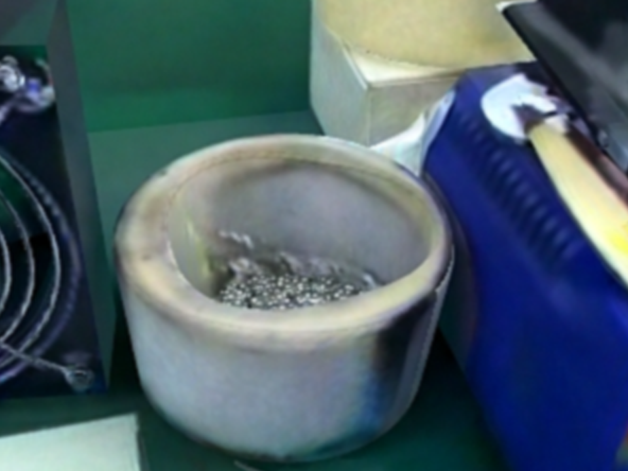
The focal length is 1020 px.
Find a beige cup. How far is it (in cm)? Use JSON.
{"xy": [279, 379], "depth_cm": 29.5}
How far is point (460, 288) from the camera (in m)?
0.34
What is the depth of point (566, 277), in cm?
27.8
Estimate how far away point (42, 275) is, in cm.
32.1
